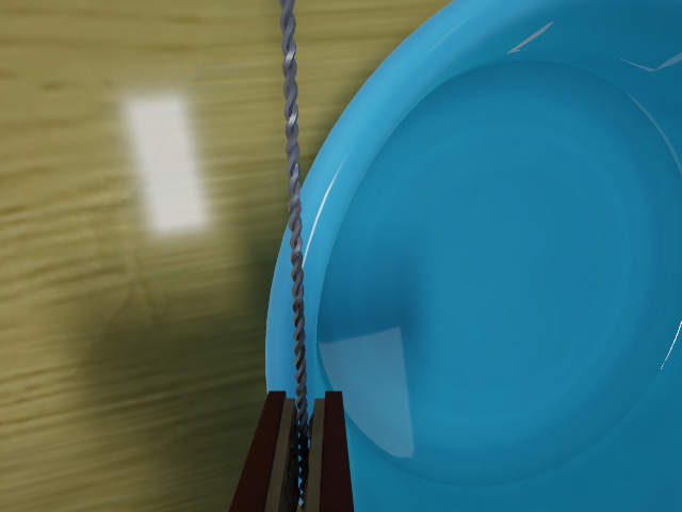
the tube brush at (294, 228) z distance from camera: 7cm
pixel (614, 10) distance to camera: 16cm
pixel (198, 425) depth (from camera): 23cm
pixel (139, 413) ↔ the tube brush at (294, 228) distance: 19cm
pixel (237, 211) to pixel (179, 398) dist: 9cm
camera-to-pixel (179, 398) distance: 23cm
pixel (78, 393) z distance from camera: 21cm
